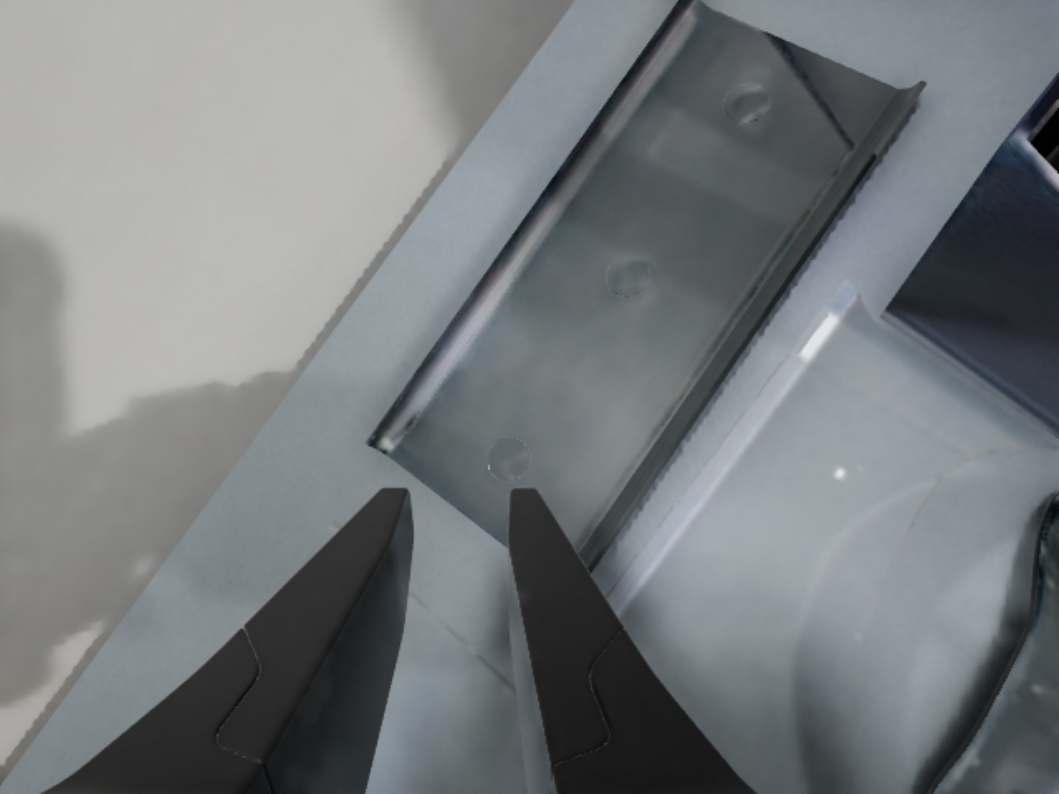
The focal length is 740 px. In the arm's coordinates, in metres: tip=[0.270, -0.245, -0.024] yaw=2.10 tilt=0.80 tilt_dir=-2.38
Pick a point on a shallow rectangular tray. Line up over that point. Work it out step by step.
Shallow rectangular tray: pixel (632, 243)
Spot straight below the gripper: (555, 531)
Error right in the picture ≈ 0.021 m
Error up in the picture ≈ 0.075 m
Picture right, in the arm's axes = (cos(yaw), sin(yaw)) = (cos(2.10), sin(2.10)) = (-0.505, 0.863)
Picture up, in the arm's axes = (-sin(yaw), cos(yaw)) = (-0.863, -0.505)
Move = error right · picture right + error up · picture up = 0.021 · (-0.505, 0.863) + 0.075 · (-0.863, -0.505) = (-0.075, -0.020) m
Goal = tip + move = (0.270, -0.245) + (-0.075, -0.020) = (0.195, -0.265) m
Length of the move = √((-0.075)² + (-0.020)²) = 0.078 m
Lined up before moving (within 0.02 m)? 0.078 ≥ 0.02, so no
